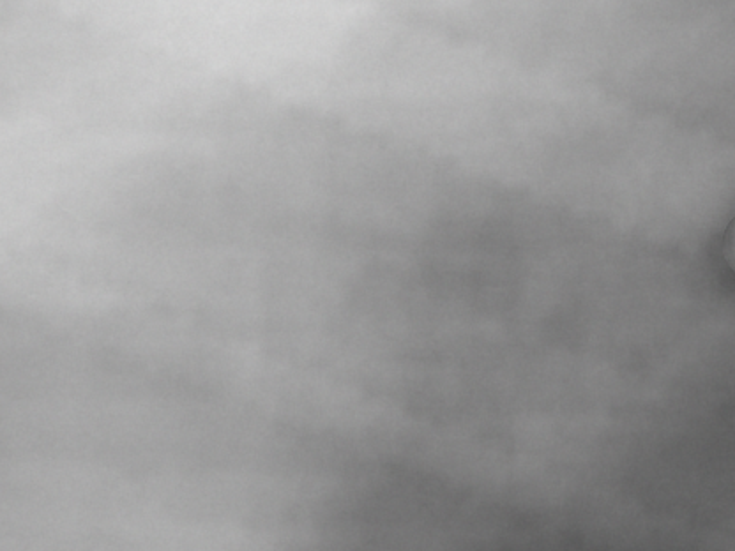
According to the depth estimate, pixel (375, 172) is 109 mm from the camera.
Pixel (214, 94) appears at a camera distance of 110 mm.
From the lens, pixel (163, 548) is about 105 mm away.
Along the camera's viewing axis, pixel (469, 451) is 106 mm out.
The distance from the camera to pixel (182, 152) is 109 mm.
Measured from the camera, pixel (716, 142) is 110 mm away.
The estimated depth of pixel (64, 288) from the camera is 108 mm.
